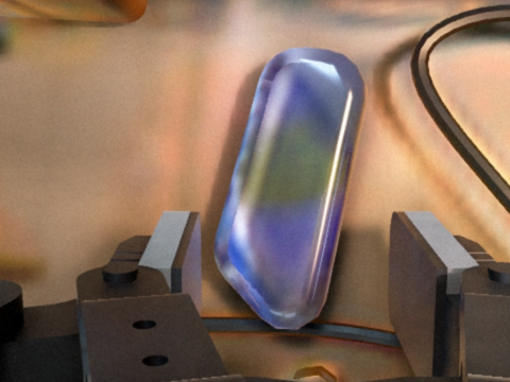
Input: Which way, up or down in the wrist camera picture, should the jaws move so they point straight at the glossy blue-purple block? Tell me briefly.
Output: Up.
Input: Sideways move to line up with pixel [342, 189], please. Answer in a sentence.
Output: That's 0.4 in right.
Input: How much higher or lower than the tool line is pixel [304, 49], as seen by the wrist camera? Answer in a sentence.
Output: Jog 1.5 in up.
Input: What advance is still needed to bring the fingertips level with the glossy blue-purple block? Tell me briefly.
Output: 0.7 in from the fingertips.
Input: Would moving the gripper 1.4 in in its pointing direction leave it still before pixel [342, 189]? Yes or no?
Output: No
